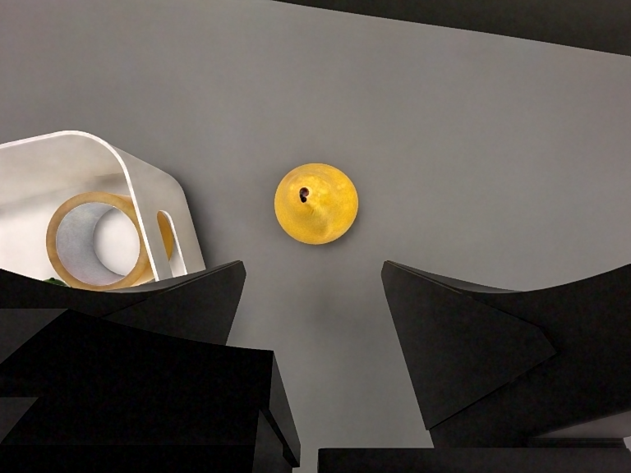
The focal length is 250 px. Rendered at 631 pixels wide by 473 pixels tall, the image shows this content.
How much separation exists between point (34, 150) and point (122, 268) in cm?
12.9

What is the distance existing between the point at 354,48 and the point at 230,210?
0.696ft

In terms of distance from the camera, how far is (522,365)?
0.048 metres

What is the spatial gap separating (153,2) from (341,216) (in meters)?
0.293

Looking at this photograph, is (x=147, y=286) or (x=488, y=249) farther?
(x=488, y=249)

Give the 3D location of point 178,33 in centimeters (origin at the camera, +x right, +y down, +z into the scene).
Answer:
(-14.0, -20.8, 25.8)

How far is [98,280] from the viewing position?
24.3cm

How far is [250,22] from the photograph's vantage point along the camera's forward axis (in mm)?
258

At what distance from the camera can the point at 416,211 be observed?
10.69 inches

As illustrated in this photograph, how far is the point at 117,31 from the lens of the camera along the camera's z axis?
10.15 inches

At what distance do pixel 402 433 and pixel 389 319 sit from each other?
0.135m

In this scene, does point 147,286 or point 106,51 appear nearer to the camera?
point 147,286

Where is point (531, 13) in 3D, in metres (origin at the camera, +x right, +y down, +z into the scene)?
(0.376, -0.387, 0.438)

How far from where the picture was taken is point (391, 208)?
0.271 meters

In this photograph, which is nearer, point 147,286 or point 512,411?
point 512,411

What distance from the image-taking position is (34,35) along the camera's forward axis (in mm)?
257

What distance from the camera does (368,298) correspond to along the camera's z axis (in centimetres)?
27.7
